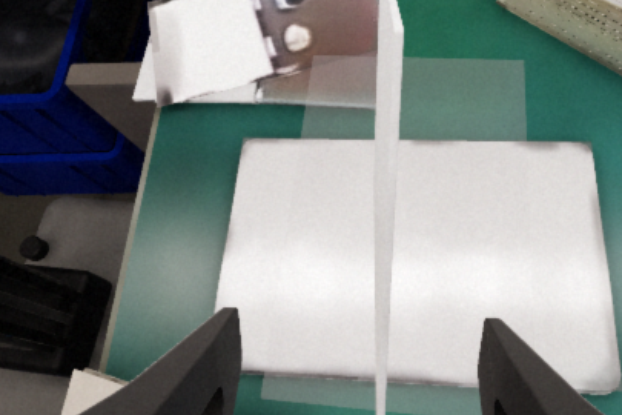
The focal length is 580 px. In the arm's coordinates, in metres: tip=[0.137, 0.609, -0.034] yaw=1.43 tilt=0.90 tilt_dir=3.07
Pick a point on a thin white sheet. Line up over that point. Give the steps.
Thin white sheet: pixel (395, 54)
Going straight down, the gripper lands at: (377, 365)
Offset right in the image ~ 0.007 m
Offset up in the image ~ 0.048 m
Image right, in the arm's axes = (cos(yaw), sin(yaw)) = (cos(1.43), sin(1.43)) = (0.140, 0.990)
Image up, in the arm's axes = (-sin(yaw), cos(yaw)) = (-0.990, 0.140)
Move = offset right * image right + offset up * image up = 0.007 * (0.140, 0.990) + 0.048 * (-0.990, 0.140) = (-0.047, 0.014) m
Target = tip + move = (0.137, 0.609) + (-0.047, 0.014) = (0.090, 0.623) m
Length of the move = sqrt((-0.047)**2 + 0.014**2) = 0.049 m
Already lined up (within 0.02 m)? 0.049 >= 0.02, so no
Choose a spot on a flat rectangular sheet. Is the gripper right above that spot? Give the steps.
Flat rectangular sheet: pixel (567, 208)
Going straight down, the gripper lands at: (377, 365)
Offset right in the image ~ 0.114 m
Offset up in the image ~ 0.125 m
Image right, in the arm's axes = (cos(yaw), sin(yaw)) = (cos(1.43), sin(1.43)) = (0.140, 0.990)
Image up, in the arm's axes = (-sin(yaw), cos(yaw)) = (-0.990, 0.140)
Move = offset right * image right + offset up * image up = 0.114 * (0.140, 0.990) + 0.125 * (-0.990, 0.140) = (-0.108, 0.130) m
Target = tip + move = (0.137, 0.609) + (-0.108, 0.130) = (0.029, 0.739) m
Length of the move = sqrt((-0.108)**2 + 0.130**2) = 0.169 m
Lined up (within 0.02 m)? 0.169 >= 0.02, so no
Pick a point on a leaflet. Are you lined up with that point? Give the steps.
Leaflet: pixel (271, 14)
Going straight down, the gripper lands at: (377, 365)
Offset right in the image ~ -0.111 m
Offset up in the image ~ 0.301 m
Image right, in the arm's axes = (cos(yaw), sin(yaw)) = (cos(1.43), sin(1.43)) = (0.140, 0.990)
Image up, in the arm's axes = (-sin(yaw), cos(yaw)) = (-0.990, 0.140)
Move = offset right * image right + offset up * image up = -0.111 * (0.140, 0.990) + 0.301 * (-0.990, 0.140) = (-0.314, -0.068) m
Target = tip + move = (0.137, 0.609) + (-0.314, -0.068) = (-0.177, 0.541) m
Length of the move = sqrt((-0.314)**2 + (-0.068)**2) = 0.321 m
Lined up (within 0.02 m)? 0.321 >= 0.02, so no
